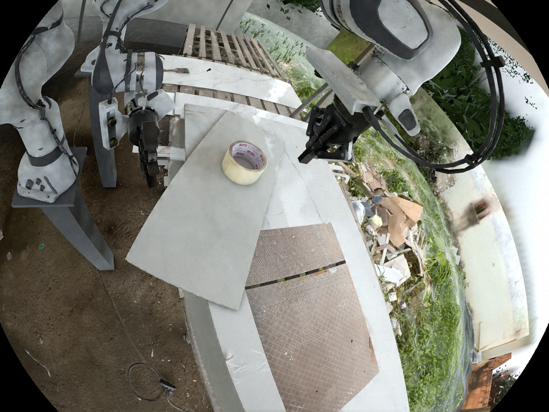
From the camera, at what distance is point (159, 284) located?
120.5 centimetres

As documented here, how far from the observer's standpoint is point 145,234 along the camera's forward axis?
290mm

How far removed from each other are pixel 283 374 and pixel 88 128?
2.41m

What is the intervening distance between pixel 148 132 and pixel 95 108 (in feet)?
2.90

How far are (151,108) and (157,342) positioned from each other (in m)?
1.39

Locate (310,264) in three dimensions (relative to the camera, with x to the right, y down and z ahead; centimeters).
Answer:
(14.8, 24.3, 82.0)

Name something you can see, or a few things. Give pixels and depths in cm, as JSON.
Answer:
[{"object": "light grey rectangular tile", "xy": [212, 256], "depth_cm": 33.5}, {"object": "large white tile", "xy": [258, 86], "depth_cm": 137.4}, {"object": "pale yellow tape roll", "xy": [235, 170], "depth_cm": 41.2}]

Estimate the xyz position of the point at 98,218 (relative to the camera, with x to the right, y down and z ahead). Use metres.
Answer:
(-1.314, 0.090, 1.137)

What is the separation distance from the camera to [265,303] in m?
0.64

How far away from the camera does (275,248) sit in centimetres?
77.3

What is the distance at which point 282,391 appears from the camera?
49.2cm

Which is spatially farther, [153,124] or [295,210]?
[295,210]

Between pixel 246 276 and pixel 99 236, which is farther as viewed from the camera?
pixel 99 236

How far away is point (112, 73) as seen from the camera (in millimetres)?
277

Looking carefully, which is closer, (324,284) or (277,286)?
(277,286)

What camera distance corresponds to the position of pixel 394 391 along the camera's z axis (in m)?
0.36

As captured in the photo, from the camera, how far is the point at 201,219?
358 mm

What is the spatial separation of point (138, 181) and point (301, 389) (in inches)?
69.56
